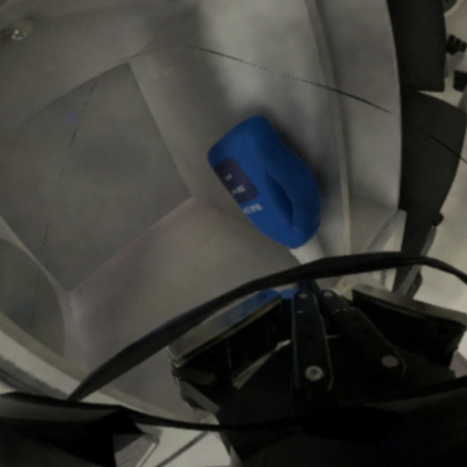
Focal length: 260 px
- Are my fingertips within 14 cm of the blue detergent bottle located at (x=238, y=166)? Reply YES or NO.
- YES.
- How far does the camera sit from the point at (x=316, y=209)? Answer in a sentence.
- The point at (x=316, y=209) sits about 17.3 cm away.
- Does the point at (x=316, y=209) lie on the left-hand or right-hand side of the gripper? Answer in a sentence.
- It's right for the point at (x=316, y=209).
- Tell the distance of the fingers tips to the point at (x=148, y=130). Answer in a sentence.
- I'd put it at 29.2 cm.
